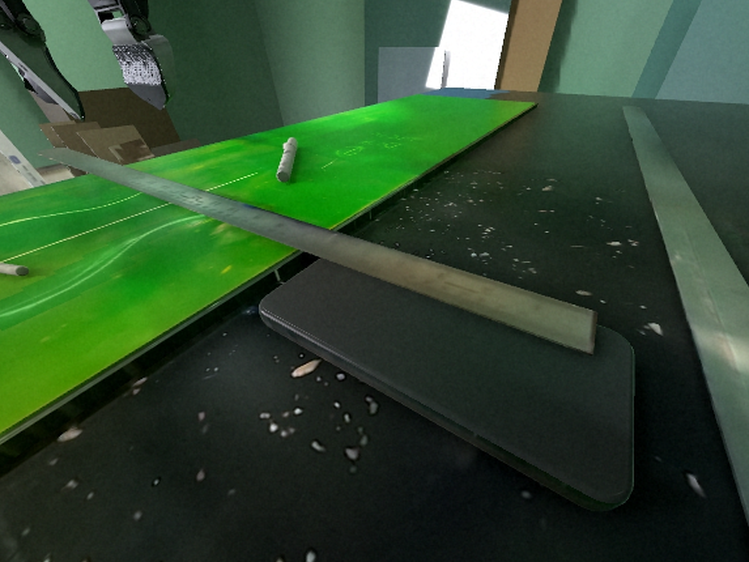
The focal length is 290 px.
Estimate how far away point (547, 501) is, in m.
0.092
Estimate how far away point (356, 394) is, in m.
0.120
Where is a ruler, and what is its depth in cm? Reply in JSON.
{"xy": [374, 263], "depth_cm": 16.8}
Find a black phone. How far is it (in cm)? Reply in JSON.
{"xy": [578, 433], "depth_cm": 9.6}
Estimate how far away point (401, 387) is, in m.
0.110
